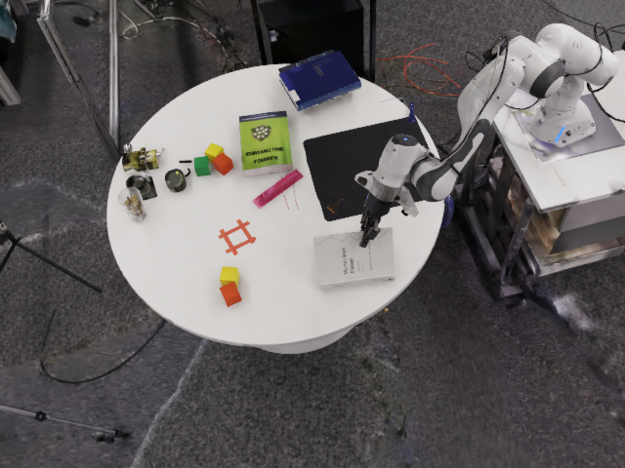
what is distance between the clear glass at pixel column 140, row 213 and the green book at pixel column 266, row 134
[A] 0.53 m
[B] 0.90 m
[A]
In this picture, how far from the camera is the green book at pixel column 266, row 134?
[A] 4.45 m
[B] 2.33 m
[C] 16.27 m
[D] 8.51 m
[B]
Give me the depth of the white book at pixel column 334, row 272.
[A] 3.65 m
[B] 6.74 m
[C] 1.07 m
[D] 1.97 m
[D]
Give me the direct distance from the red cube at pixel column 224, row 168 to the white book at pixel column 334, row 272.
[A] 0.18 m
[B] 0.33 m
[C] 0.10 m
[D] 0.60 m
[D]
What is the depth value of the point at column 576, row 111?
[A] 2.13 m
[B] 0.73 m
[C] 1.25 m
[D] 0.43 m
[A]
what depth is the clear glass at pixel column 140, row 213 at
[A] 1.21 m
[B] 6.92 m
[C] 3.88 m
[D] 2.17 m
[D]
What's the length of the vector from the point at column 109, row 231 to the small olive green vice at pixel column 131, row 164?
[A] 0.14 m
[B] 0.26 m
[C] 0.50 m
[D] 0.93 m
[B]
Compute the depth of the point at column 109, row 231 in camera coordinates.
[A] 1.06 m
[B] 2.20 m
[B]
